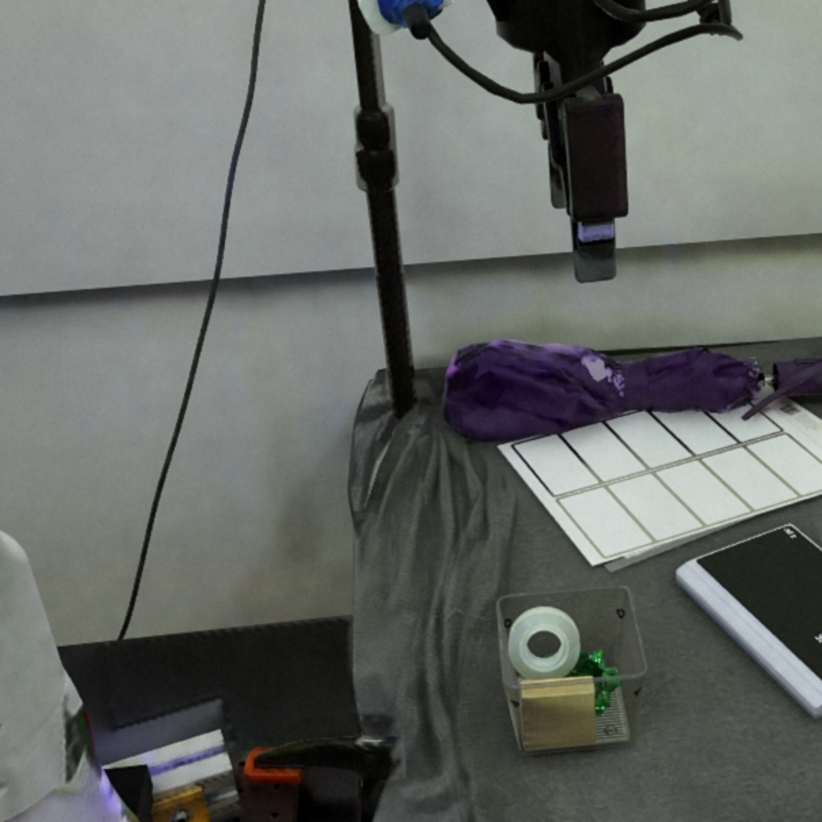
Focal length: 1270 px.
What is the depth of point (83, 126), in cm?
120.3
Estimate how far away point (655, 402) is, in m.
1.300
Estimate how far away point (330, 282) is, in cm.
134.1
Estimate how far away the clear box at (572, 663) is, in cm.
92.1
